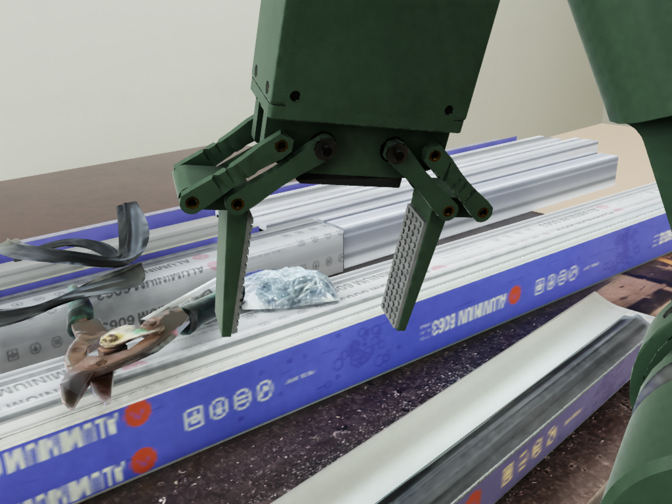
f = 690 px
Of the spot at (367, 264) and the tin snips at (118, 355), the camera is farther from the spot at (367, 264).
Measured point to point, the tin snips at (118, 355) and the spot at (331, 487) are 16.6 cm apart.
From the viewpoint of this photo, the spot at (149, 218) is 85.3 cm away.
